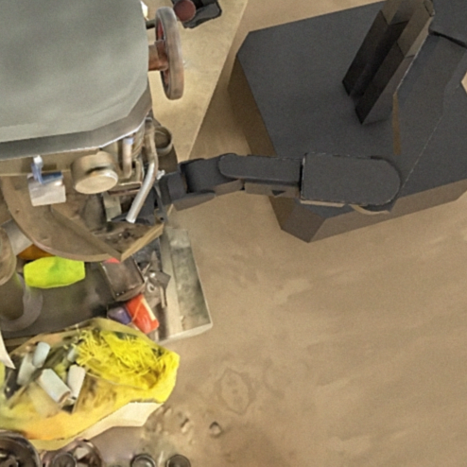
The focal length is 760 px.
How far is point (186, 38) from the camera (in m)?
2.02
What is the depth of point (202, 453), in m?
1.99
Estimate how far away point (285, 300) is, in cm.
216.9
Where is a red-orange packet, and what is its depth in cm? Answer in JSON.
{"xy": [140, 305], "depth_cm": 192.4}
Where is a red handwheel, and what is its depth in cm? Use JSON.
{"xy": [166, 20], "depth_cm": 109.2}
